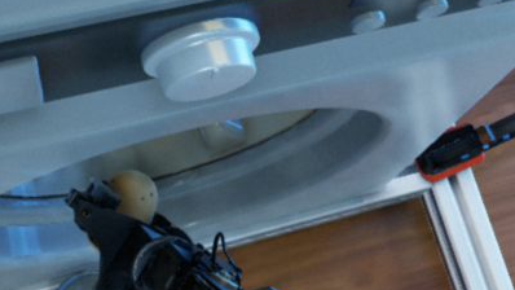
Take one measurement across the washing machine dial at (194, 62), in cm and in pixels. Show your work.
Actual span ≈ 4.7 cm
Endpoints: (154, 76), (258, 41)
Span in the image = sqrt((258 - 154)^2 + (76 - 41)^2) = 110 px
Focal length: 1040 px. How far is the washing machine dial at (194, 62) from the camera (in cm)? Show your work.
Distance = focal length * actual span / span in the image = 1040 * 4.7 / 110 = 44.4 cm
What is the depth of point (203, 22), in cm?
41.3
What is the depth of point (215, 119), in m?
0.502
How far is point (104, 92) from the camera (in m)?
0.464
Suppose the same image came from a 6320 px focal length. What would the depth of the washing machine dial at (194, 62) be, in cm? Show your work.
Distance = focal length * actual span / span in the image = 6320 * 4.7 / 110 = 270.0 cm
